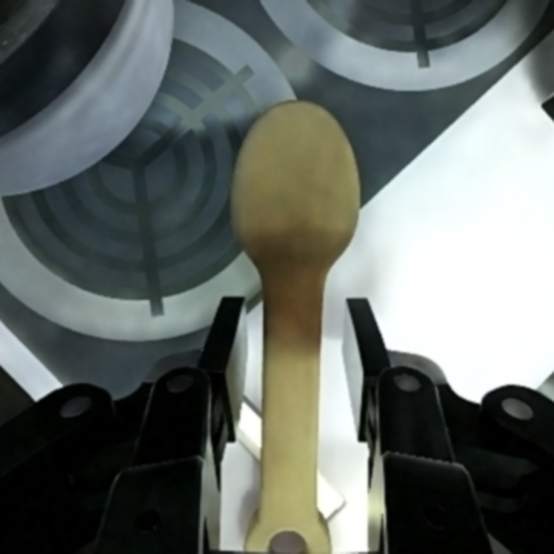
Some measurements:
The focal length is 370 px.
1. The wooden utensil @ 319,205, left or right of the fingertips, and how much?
Right by 0.8 cm
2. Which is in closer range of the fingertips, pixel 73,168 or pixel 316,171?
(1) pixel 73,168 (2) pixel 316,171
(2) pixel 316,171
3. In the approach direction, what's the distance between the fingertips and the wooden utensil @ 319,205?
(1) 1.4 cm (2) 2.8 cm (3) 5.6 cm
(1) 1.4 cm
